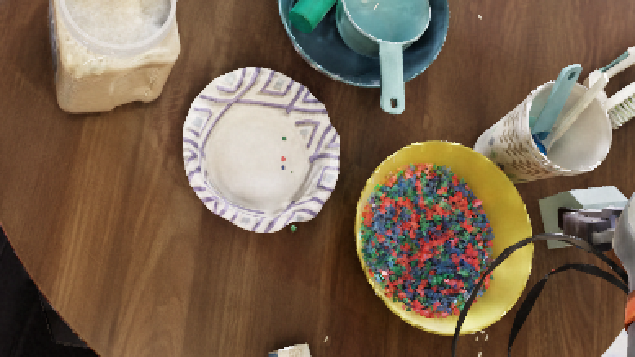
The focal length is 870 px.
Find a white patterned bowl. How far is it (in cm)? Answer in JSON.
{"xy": [279, 142], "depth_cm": 84.5}
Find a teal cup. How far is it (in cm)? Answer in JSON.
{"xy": [395, 2], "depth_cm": 89.4}
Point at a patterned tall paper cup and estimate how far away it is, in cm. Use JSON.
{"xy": [510, 141], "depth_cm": 81.4}
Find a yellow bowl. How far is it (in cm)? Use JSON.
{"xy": [500, 215], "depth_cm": 83.9}
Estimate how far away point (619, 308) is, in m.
0.896
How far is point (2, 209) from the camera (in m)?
0.762
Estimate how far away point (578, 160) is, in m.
0.824
